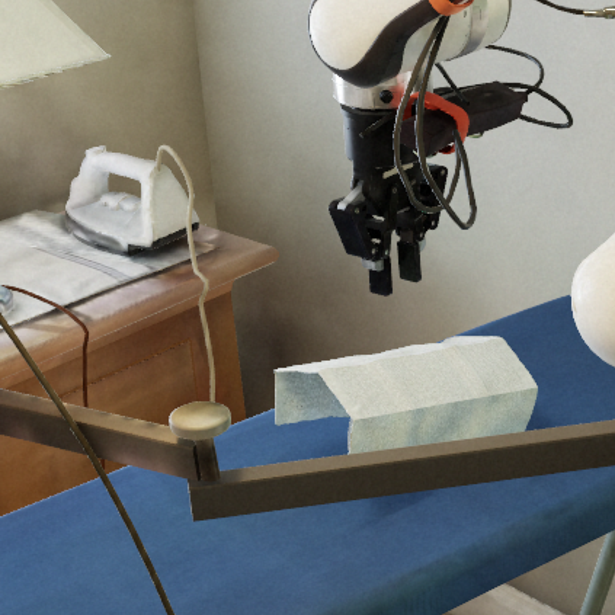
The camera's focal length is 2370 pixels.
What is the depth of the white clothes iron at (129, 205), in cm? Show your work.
Actual size ~ 14.3 cm
Opposite edges: (116, 254), (143, 158)
Size in the image = sqrt((143 - 116)**2 + (254 - 158)**2) = 100 px
Depth = focal length * actual size / size in the image = 2370 * 14.3 / 100 = 338.9 cm
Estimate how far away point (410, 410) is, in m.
2.115
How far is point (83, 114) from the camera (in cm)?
366.0
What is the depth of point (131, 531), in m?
1.533
